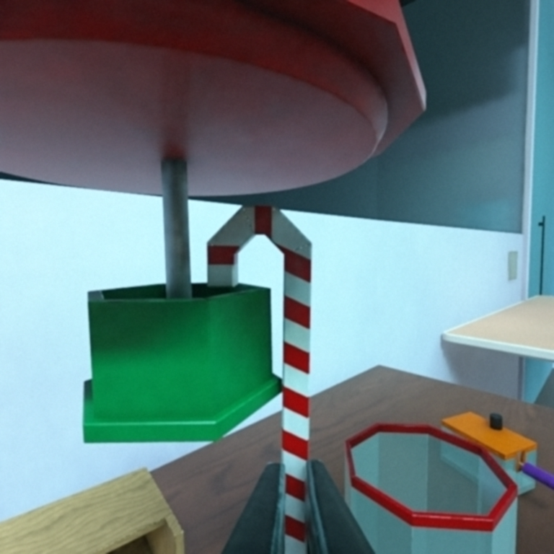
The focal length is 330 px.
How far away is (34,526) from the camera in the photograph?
233 millimetres

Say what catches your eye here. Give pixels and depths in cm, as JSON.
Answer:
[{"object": "cane", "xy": [244, 222], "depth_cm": 7.7}]

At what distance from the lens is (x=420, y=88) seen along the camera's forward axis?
5.9cm

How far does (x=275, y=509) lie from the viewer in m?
0.06

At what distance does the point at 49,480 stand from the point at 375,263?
2.444 ft

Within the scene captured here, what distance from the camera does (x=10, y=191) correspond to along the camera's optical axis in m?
0.35

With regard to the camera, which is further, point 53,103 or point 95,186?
point 95,186

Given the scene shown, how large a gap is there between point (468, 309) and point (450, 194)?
46.1 centimetres

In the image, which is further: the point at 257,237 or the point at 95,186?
the point at 257,237

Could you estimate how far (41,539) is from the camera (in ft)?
0.73

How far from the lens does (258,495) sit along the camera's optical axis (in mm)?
68

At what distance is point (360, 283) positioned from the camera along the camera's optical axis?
0.81 metres

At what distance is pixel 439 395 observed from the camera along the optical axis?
0.68 meters

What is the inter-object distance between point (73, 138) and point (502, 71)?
189.3cm

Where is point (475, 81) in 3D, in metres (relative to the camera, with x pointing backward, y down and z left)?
(-1.236, -0.726, -0.736)

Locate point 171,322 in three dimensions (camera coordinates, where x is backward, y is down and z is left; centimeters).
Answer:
(-6.4, 0.9, 2.0)

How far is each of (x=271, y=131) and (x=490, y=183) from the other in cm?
164.3

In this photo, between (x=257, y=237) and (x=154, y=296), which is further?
(x=257, y=237)
